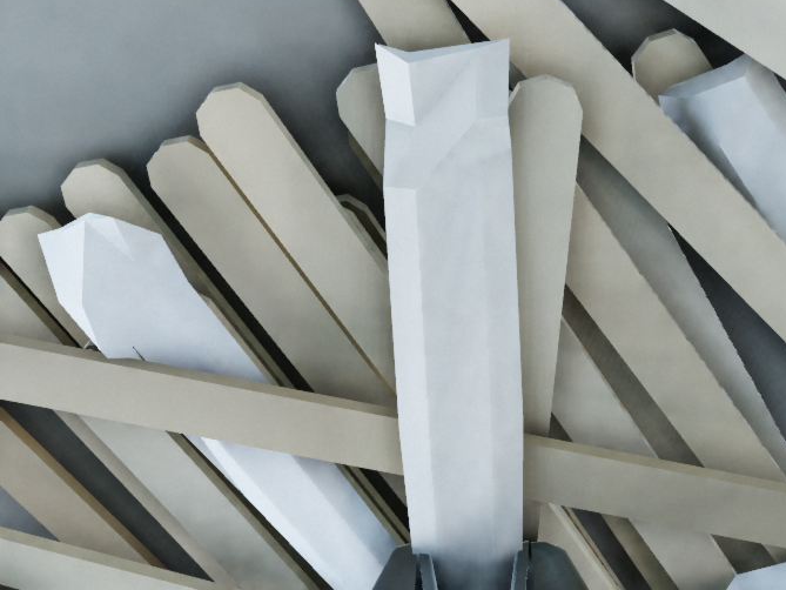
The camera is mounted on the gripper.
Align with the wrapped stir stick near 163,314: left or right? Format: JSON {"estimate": "left"}
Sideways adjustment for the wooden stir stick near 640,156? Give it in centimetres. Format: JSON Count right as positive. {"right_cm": 1.3}
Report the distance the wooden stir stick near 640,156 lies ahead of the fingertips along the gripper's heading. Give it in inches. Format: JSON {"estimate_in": 0.3}
